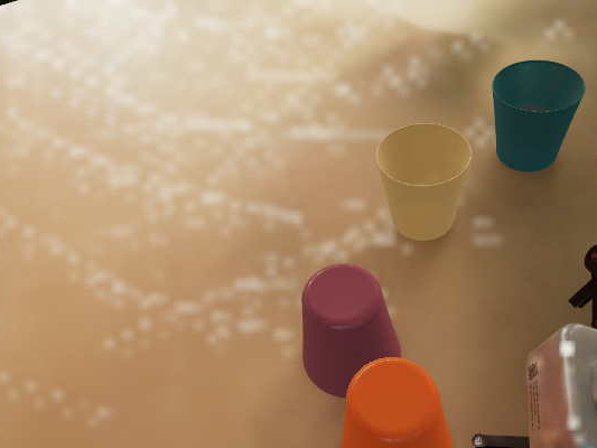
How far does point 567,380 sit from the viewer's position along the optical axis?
17.3 cm

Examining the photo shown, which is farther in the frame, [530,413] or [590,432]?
[530,413]

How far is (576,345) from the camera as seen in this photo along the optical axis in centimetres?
18.0

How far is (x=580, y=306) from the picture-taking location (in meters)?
0.388

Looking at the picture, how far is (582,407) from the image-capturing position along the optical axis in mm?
167

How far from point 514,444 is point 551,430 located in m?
0.152

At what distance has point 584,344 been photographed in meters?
0.180

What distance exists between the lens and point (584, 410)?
16.7 centimetres

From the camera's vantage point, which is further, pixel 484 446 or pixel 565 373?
pixel 484 446

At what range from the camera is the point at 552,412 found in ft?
0.572

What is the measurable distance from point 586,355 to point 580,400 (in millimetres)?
16

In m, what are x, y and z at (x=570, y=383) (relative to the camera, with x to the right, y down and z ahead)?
(0.079, 0.046, 0.172)

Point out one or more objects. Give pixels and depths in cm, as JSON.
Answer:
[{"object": "purple plastic cup", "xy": [367, 333], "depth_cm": 41.3}, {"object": "blue plastic cup", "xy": [523, 128], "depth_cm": 53.5}, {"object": "yellow plastic cup", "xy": [418, 194], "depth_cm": 48.6}]

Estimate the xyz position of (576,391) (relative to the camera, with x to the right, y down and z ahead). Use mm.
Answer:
(79, 48, 170)

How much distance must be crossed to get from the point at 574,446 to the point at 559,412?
0.034 ft

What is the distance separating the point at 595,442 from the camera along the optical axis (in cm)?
16.1

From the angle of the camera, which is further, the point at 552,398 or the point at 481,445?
the point at 481,445
